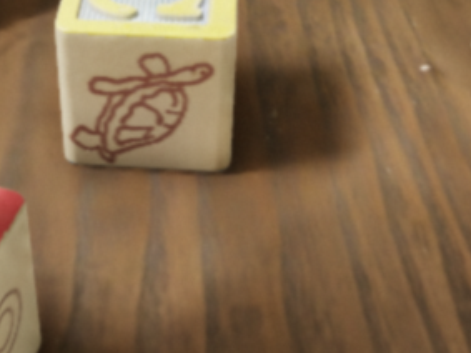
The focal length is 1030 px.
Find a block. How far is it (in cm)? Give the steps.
Location: (140, 59)
Endpoints: (56, 51), (236, 57)
Size in the image = sqrt((236 - 56)**2 + (57 - 51)**2) = 180 px
Physical size ~ 3.0 cm
Depth = focal length * physical size / size in the image = 1030 * 3.0 / 180 = 17.2 cm
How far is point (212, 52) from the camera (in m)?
0.169
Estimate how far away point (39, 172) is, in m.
0.186
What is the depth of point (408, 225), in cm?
17.4
